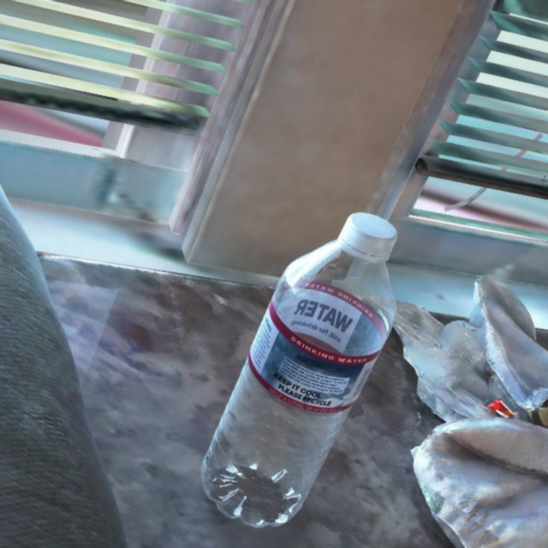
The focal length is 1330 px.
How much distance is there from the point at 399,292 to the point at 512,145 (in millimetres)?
163

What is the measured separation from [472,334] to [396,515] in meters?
0.173

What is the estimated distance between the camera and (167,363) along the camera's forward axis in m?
0.853

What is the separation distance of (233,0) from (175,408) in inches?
11.89

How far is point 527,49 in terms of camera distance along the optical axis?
1025mm

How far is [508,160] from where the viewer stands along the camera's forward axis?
1.077m

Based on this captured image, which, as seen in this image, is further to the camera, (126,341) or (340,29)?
(340,29)

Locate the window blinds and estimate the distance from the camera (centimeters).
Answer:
(456, 172), 106.2 centimeters

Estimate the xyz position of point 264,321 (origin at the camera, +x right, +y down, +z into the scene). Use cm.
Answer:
(-0.5, 2.5, 71.0)

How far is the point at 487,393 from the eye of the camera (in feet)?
3.016

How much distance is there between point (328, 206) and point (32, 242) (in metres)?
0.230

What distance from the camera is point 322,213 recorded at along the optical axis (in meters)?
1.047

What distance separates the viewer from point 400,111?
1005mm

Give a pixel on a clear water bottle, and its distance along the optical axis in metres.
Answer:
[343, 303], 0.675 metres

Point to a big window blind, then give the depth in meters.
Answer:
[153,115], 0.995 meters

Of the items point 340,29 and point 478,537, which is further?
point 340,29

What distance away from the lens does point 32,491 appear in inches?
20.30

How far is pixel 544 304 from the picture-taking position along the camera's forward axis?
120.7cm

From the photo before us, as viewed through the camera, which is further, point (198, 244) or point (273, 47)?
point (198, 244)

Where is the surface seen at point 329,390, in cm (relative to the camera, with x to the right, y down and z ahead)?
(2.9, 6.1, 69.7)
